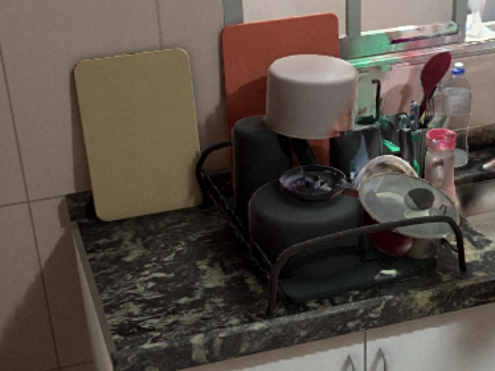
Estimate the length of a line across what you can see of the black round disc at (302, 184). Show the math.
Physical size ≈ 12.2 cm
Endpoints: (279, 184), (345, 184)
Apparent size = 345 - 279 = 66 px
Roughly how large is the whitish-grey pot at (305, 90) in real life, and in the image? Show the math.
Physical size ≈ 17.1 cm
Endpoints: (266, 94), (355, 99)
Apparent size = √((355 - 266)² + (99 - 94)²) = 89 px
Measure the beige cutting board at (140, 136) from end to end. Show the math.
Physical size ≈ 32.9 cm
Endpoints: (129, 53), (151, 213)
Apparent size = √((151 - 129)² + (213 - 53)²) = 162 px
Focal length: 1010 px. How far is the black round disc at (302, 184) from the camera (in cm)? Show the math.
Depth = focal length · physical size / apparent size = 1010 · 12.2 / 66 = 186.7 cm
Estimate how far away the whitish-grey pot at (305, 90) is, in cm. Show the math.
Depth = focal length · physical size / apparent size = 1010 · 17.1 / 89 = 194.1 cm
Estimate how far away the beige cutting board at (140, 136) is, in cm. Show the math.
Depth = focal length · physical size / apparent size = 1010 · 32.9 / 162 = 205.1 cm
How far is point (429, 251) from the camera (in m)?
1.852
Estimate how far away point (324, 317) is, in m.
1.722
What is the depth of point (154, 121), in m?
2.035
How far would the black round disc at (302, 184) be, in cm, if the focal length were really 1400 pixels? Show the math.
Depth = focal length · physical size / apparent size = 1400 · 12.2 / 66 = 258.8 cm
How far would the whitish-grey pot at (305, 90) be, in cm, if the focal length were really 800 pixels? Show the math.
Depth = focal length · physical size / apparent size = 800 · 17.1 / 89 = 153.7 cm
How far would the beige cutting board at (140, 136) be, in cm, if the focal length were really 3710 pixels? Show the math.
Depth = focal length · physical size / apparent size = 3710 · 32.9 / 162 = 753.5 cm
